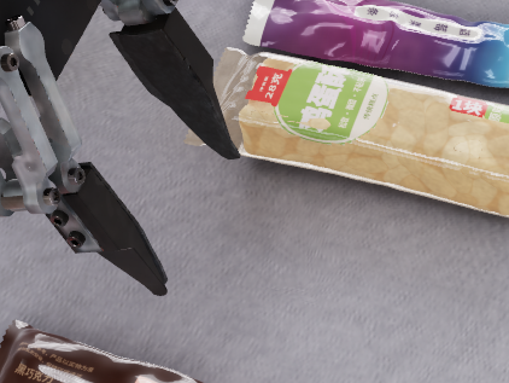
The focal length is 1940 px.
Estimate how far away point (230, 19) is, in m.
0.82
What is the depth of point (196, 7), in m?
0.83
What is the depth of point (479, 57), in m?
0.79
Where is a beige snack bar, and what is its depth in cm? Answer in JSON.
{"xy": [253, 88], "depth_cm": 75.8}
